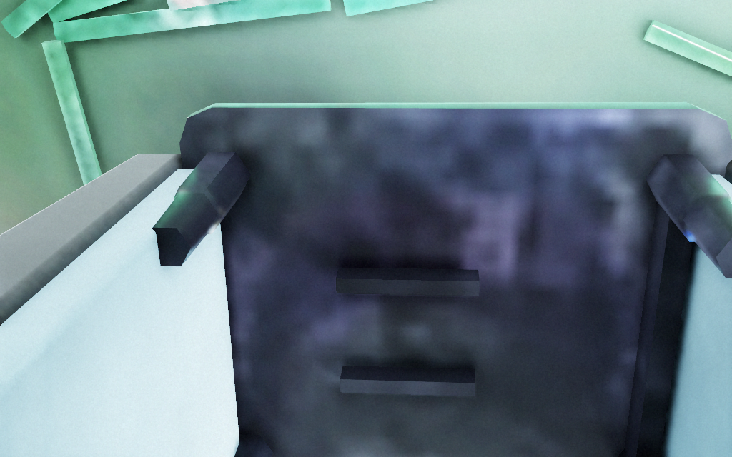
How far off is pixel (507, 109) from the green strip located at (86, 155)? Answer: About 2.9 inches.
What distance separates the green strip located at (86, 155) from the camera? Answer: About 4.5 inches.
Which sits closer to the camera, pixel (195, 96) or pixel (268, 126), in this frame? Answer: Pixel (268, 126).
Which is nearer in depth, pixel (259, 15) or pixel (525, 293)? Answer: Pixel (525, 293).
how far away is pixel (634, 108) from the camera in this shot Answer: About 2.4 inches.
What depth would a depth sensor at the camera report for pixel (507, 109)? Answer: About 2.4 inches.
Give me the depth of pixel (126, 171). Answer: About 2.4 inches.
